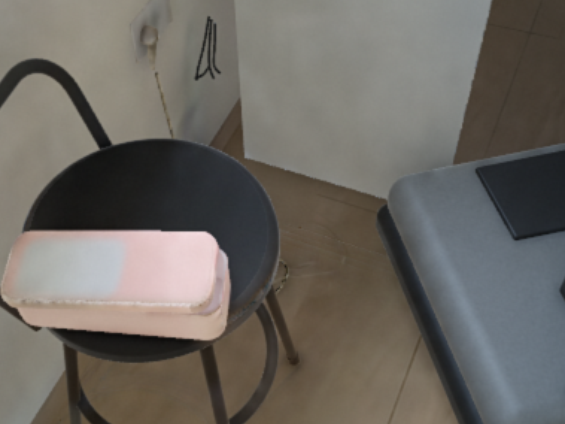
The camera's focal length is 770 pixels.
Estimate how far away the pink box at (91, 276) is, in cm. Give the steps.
Real span ≈ 22.0 cm
Edges: (6, 269), (231, 288)
Apparent span = √((231 - 6)² + (288 - 269)²) = 226 px
Depth = focal length × real span / apparent span = 770 × 22.0 / 226 = 75.0 cm
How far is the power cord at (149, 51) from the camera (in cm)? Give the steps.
Real span ≈ 6.5 cm
Edges: (149, 25), (149, 68)
Apparent span = 68 - 25 = 43 px
Depth = focal length × real span / apparent span = 770 × 6.5 / 43 = 116.4 cm
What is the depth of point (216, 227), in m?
0.84
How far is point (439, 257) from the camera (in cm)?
116.1
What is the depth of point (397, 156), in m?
1.39
